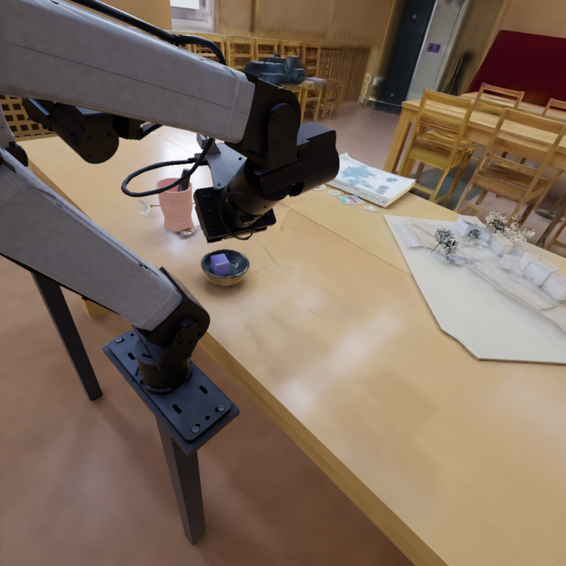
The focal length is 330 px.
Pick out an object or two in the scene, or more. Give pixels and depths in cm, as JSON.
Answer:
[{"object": "dark round bowl", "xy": [239, 267], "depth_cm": 66.4}, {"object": "white book", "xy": [383, 182], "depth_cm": 107.3}, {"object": "pink cup", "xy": [176, 220], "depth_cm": 74.5}]

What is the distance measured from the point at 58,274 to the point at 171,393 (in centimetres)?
22.8

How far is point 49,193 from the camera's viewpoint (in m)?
0.239

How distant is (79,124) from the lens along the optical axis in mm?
409

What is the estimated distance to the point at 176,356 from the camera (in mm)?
383

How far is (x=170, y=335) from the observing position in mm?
369

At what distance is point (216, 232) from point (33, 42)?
0.264m

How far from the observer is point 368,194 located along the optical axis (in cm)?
101.1

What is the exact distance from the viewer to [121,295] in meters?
0.311

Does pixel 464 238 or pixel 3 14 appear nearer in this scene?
pixel 3 14

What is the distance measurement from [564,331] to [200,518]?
3.029 feet

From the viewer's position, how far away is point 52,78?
192 millimetres

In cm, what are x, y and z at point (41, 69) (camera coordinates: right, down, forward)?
(-13.6, -12.0, 18.7)

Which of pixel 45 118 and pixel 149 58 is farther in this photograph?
pixel 45 118

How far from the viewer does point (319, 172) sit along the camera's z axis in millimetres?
386

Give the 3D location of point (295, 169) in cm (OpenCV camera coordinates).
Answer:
(1.4, -12.4, 36.5)

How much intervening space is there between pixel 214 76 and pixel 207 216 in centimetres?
19.5

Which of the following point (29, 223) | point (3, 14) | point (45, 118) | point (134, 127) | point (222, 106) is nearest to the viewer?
point (3, 14)
